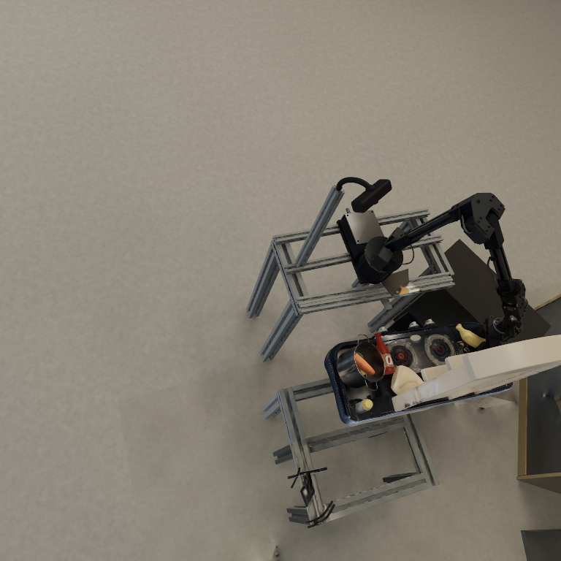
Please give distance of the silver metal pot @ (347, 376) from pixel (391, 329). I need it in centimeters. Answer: Approx. 35.1 cm
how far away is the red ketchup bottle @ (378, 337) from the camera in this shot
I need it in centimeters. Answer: Approx. 110.7 cm
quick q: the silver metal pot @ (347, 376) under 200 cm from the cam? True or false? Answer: True
